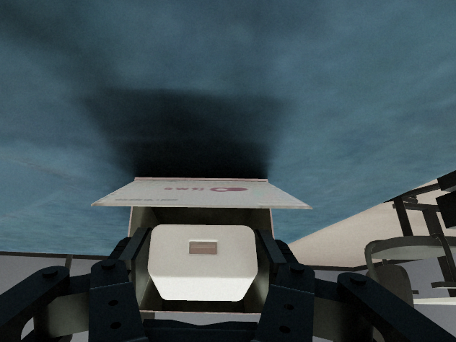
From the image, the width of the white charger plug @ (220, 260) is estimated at 5.0 cm.
